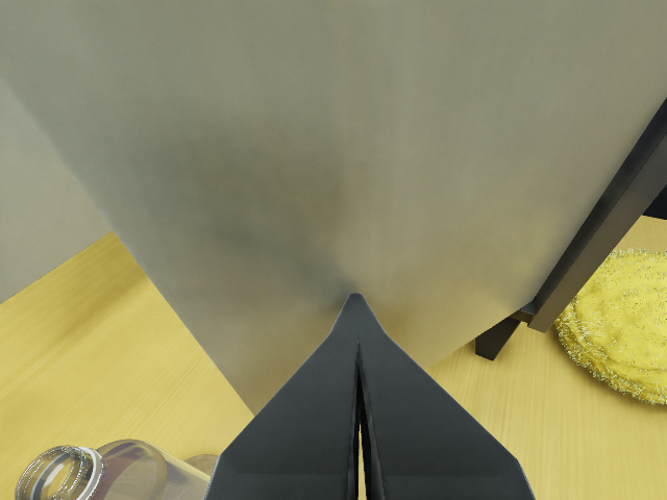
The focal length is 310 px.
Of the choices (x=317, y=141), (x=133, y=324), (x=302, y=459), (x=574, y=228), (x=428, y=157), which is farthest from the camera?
(x=133, y=324)

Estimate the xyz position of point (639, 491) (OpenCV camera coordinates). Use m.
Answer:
(0.255, 0.201, 0.259)

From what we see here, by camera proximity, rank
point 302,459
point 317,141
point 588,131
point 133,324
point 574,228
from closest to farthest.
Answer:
point 302,459 < point 317,141 < point 588,131 < point 574,228 < point 133,324

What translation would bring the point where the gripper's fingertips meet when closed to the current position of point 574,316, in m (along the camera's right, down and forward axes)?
(0.235, 0.046, 0.196)

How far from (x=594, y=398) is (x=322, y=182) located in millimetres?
390

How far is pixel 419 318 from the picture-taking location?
16.1 cm

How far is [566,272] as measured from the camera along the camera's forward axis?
0.712ft

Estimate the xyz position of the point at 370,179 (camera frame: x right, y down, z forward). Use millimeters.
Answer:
(10, -19, 83)

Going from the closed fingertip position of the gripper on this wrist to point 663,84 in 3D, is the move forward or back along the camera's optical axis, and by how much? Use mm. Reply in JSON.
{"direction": "forward", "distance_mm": 20}

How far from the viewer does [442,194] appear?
0.10 metres

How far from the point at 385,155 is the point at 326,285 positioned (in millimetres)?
45

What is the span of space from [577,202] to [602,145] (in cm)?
3.9

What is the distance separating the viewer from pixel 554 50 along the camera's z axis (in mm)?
89

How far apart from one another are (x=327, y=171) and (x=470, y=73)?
4.4 cm

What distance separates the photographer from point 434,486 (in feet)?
0.13

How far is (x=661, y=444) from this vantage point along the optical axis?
0.28m

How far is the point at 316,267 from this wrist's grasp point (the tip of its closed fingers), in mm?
31

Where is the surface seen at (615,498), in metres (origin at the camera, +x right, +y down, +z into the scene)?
(0.233, 0.206, 0.257)

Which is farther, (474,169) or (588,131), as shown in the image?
(588,131)

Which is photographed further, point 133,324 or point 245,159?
point 133,324

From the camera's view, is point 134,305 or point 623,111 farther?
point 134,305

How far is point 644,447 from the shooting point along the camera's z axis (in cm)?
28.0

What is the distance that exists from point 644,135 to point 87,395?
52.7 cm

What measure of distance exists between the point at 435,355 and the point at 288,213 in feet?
0.60

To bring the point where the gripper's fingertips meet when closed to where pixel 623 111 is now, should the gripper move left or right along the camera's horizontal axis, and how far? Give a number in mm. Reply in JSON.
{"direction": "right", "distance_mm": 117}

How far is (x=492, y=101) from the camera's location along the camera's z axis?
8.9cm

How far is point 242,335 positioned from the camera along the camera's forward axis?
9.7 cm
